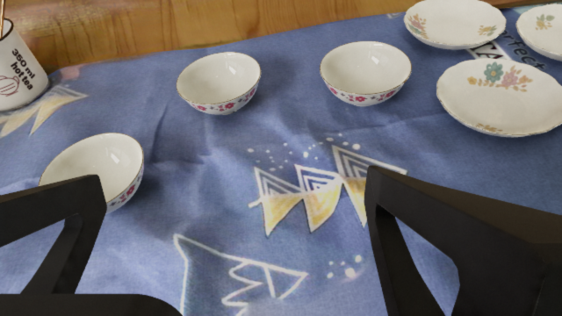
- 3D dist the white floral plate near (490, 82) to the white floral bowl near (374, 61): 12 cm.
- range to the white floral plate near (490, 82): 39 cm.
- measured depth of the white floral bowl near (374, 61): 41 cm.
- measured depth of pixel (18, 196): 9 cm.
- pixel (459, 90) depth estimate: 38 cm.
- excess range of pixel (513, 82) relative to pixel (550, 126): 6 cm.
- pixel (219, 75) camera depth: 43 cm.
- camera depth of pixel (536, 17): 44 cm.
